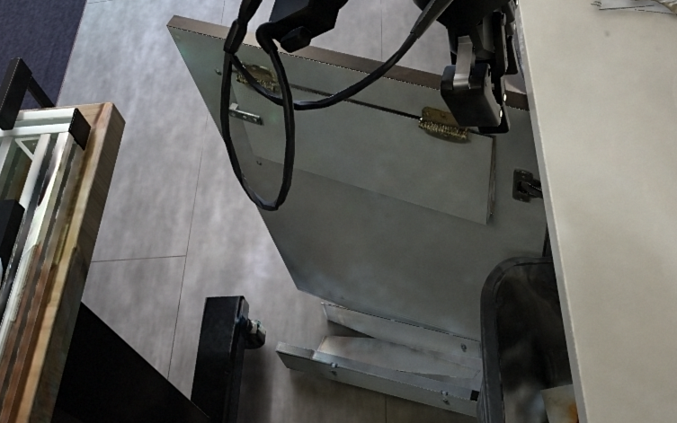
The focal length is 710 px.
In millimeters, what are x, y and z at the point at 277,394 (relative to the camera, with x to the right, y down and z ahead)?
(-124, 373, 1440)

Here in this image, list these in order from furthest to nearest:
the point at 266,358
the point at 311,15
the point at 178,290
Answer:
the point at 178,290
the point at 266,358
the point at 311,15

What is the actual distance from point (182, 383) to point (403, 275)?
0.61 m

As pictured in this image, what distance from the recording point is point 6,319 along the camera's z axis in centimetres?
71.6

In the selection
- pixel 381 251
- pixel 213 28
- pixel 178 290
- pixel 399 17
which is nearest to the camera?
pixel 213 28

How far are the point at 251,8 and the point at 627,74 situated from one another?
0.37 m

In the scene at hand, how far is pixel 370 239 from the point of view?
1.09 m

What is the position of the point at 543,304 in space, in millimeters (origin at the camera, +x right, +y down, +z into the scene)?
(263, 119, 920)

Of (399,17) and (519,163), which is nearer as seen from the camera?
(519,163)

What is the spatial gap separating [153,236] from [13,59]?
0.86m

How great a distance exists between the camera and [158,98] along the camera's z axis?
1.94 metres

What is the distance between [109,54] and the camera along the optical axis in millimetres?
2072

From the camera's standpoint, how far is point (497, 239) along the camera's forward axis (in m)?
0.92

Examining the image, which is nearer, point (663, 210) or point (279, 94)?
point (663, 210)

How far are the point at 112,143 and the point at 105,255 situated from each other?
86.0 centimetres

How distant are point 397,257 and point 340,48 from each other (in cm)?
97.3

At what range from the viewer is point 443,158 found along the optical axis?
80.3cm

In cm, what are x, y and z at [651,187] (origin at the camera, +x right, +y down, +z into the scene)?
(24.9, -1.9, 57.3)

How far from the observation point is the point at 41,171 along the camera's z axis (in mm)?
827

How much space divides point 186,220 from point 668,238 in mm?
1316

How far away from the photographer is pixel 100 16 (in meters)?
2.17

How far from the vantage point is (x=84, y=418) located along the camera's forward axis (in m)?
0.85
